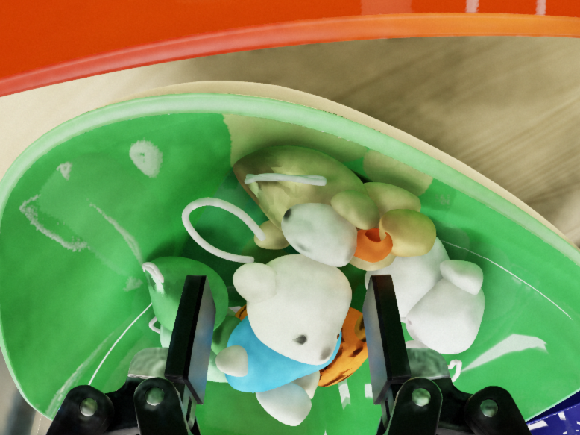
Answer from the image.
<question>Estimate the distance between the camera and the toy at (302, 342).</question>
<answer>115 millimetres</answer>
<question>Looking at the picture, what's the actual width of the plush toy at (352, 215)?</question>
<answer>33 millimetres</answer>
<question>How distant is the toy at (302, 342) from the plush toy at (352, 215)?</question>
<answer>46 millimetres</answer>
